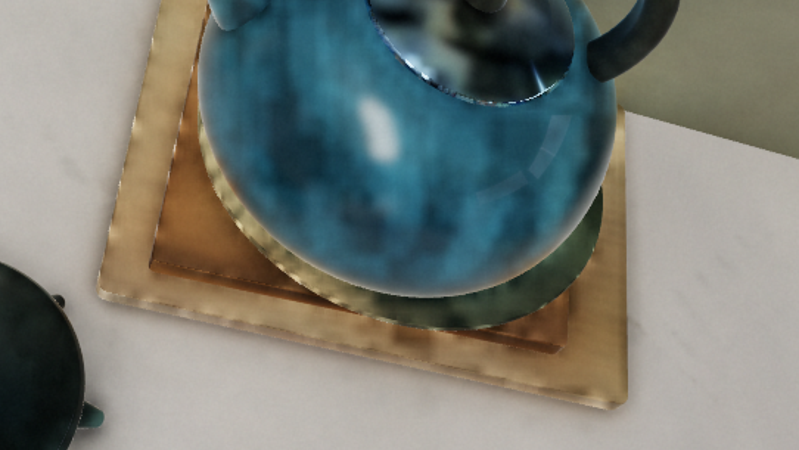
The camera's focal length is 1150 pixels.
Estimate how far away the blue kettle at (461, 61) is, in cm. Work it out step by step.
Real size ≈ 19.8 cm
Endpoints: (197, 68), (647, 57)
Apparent size = √((647 - 197)² + (68 - 57)²) = 450 px
Depth = focal length × real size / apparent size = 1150 × 19.8 / 450 = 50.6 cm
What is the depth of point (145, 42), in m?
0.642
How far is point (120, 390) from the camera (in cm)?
53.8
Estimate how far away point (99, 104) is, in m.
0.613
